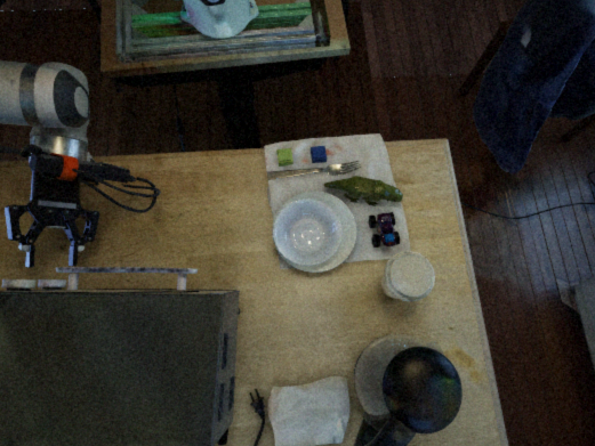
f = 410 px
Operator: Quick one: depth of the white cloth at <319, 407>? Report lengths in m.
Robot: 0.737 m.
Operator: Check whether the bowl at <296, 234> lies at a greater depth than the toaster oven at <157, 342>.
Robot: Yes.
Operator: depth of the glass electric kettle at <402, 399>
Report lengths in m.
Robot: 0.556 m.
